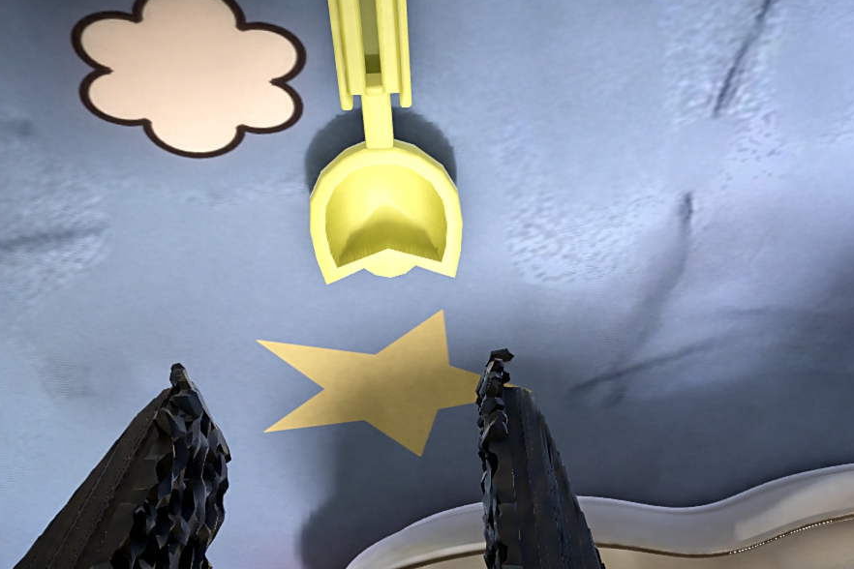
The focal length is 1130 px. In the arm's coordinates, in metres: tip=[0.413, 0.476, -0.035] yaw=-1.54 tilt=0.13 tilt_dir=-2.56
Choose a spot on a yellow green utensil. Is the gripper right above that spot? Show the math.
Yellow green utensil: at (384, 180)
Going straight down, the gripper lands at: (350, 92)
Error right in the picture ≈ 0.003 m
Error up in the picture ≈ -0.024 m
Picture right, in the arm's axes = (cos(yaw), sin(yaw)) = (cos(-1.54), sin(-1.54)) = (0.031, -1.000)
Picture up, in the arm's axes = (-sin(yaw), cos(yaw)) = (1.000, 0.031)
Move = error right * picture right + error up * picture up = 0.003 * (0.031, -1.000) + (-0.024) * (1.000, 0.031) = (-0.024, -0.004) m
New position = tip + move = (0.413, 0.476) + (-0.024, -0.004) = (0.389, 0.472) m
Distance to move = sqrt((-0.024)^2 + (-0.004)^2) = 0.024 m
Lined up (within 0.02 m)? 0.024 >= 0.02, so no
